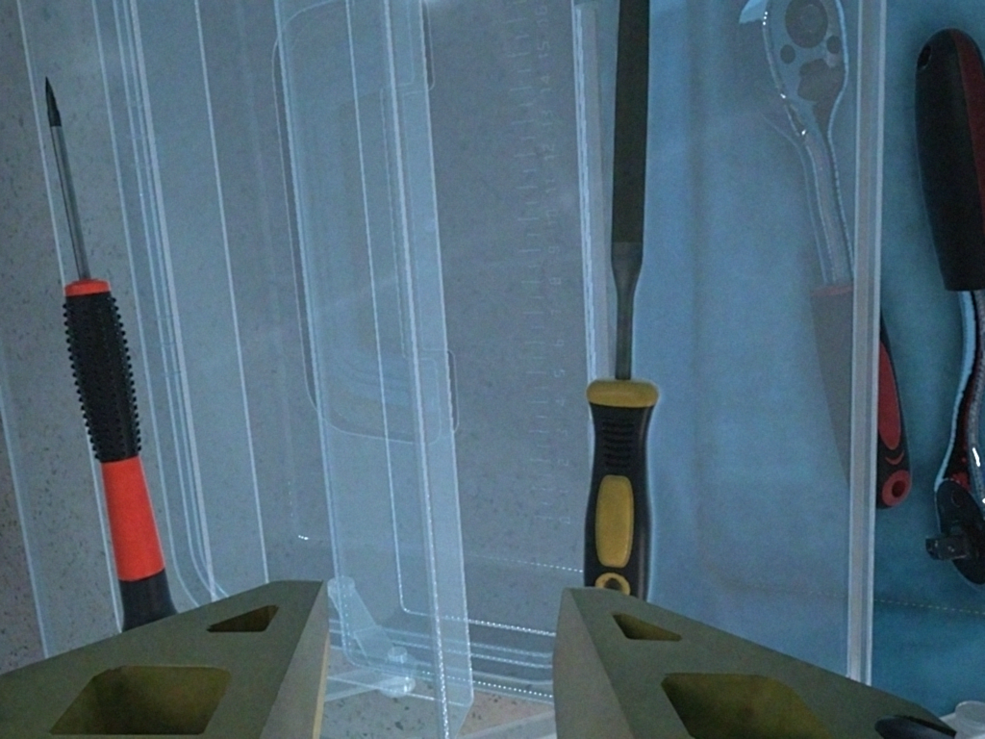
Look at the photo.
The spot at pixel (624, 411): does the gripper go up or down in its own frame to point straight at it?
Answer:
Down.
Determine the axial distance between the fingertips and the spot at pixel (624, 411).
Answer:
9.5 centimetres.
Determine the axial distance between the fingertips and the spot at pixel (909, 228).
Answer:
15.6 centimetres.
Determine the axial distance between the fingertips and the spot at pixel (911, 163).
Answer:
16.1 centimetres.
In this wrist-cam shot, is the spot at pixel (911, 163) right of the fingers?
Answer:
Yes.
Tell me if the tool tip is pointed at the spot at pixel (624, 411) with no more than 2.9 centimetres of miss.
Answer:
No.
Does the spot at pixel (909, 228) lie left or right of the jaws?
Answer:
Right.
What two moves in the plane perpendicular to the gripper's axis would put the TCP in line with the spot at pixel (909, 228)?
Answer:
13.1 centimetres to the right; 1.1 centimetres down.
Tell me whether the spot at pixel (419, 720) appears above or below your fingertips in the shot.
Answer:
Below.
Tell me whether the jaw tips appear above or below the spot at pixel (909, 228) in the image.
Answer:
Below.
